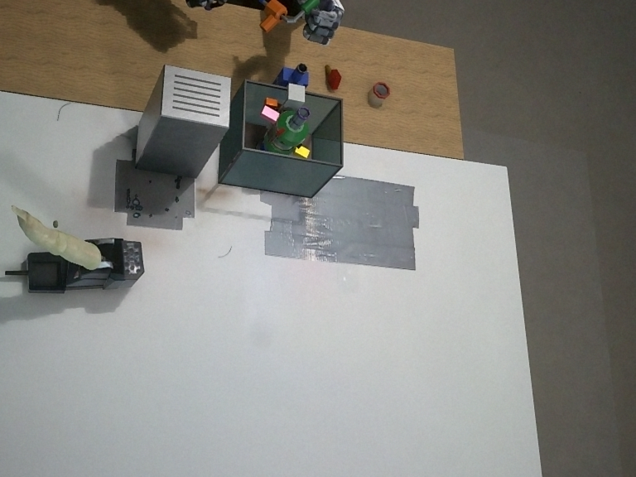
<question>Which of the power supply at 191,105 and the cup at 380,91 is at the greater distance from the camera?</question>
<answer>The cup is the more distant one.</answer>
<question>Estimate how far from the lens the spout at 275,12 is.</question>
<answer>About 1.57m.</answer>
<question>Next: depth of the spot at 456,5 minus depth of the spot at 514,450.</question>
<answer>1.37m, approximately.</answer>
<question>Can you tell me whether the spot at 600,271 or the spot at 270,118 is closer to the camera?</question>
<answer>The spot at 270,118 is closer.</answer>
